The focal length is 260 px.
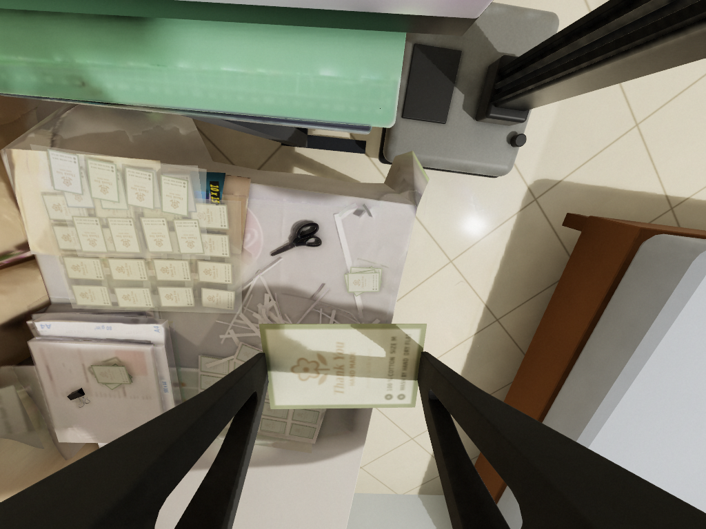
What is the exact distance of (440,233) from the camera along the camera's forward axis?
1.210 meters

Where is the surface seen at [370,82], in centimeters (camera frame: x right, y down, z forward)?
(1.2, -12.9, 18.4)

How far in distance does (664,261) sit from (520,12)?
2.848 feet

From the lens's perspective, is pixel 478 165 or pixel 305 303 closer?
pixel 305 303

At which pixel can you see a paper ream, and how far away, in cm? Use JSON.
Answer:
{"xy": [58, 328], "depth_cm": 49.7}

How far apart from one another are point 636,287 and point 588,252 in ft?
0.713

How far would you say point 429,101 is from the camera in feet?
2.735

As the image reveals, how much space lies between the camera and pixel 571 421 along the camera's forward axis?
103.8cm

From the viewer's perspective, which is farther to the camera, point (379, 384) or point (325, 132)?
point (325, 132)

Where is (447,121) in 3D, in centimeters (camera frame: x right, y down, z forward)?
(31.4, -47.4, 86.1)

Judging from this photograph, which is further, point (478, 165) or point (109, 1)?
point (478, 165)

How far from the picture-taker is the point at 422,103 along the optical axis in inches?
32.90

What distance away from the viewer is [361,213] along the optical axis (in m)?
0.484

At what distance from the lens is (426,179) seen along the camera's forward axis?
0.667m

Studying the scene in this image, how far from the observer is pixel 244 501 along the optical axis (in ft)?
2.663

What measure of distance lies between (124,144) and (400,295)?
114.2cm

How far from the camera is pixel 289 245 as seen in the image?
1.642ft

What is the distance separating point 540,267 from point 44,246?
1.690m
